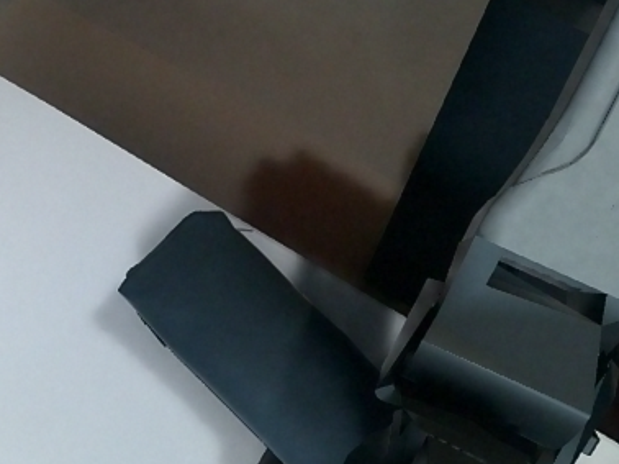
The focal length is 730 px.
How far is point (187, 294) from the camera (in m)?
0.417
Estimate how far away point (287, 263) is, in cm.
49.1
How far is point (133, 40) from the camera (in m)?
1.516
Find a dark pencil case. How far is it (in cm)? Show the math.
Pixel: (279, 361)
Opposite edges: (227, 408), (322, 313)
Span in the image = √((322 − 227)² + (408 − 313)²) = 134 px
Actual span ≈ 7.7 cm
Distance from the camera = focal length × actual span / span in the image = 730 × 7.7 / 134 = 41.9 cm
